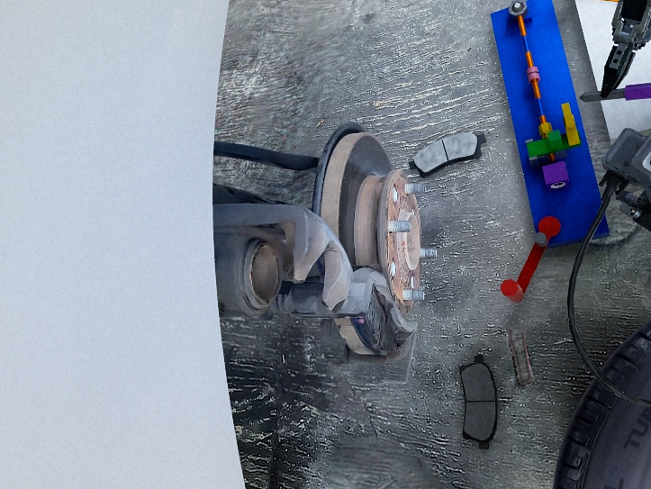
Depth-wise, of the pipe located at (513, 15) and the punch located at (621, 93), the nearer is the punch.
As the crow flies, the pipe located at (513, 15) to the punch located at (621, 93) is 0.292 meters.
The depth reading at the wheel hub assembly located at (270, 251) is 0.526 meters.
